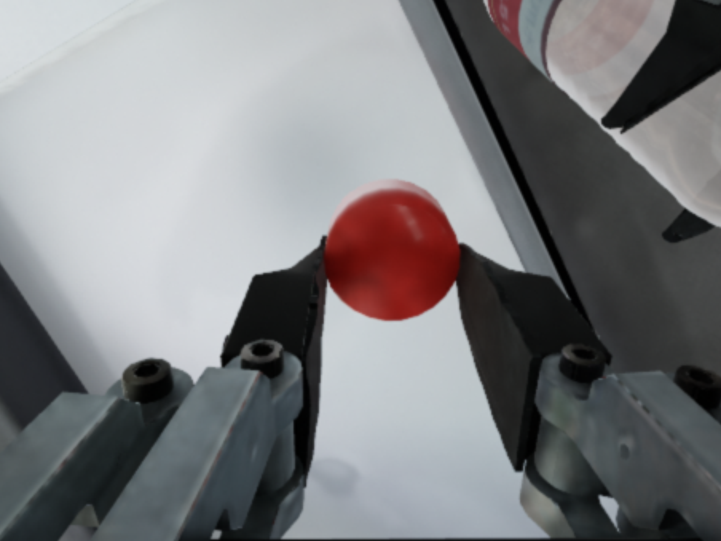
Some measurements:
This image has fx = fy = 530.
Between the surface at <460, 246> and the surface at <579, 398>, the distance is 0.062 m.
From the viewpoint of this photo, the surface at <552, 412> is 0.068 m away.
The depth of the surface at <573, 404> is 0.065 m.
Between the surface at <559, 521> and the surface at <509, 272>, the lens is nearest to the surface at <559, 521>.
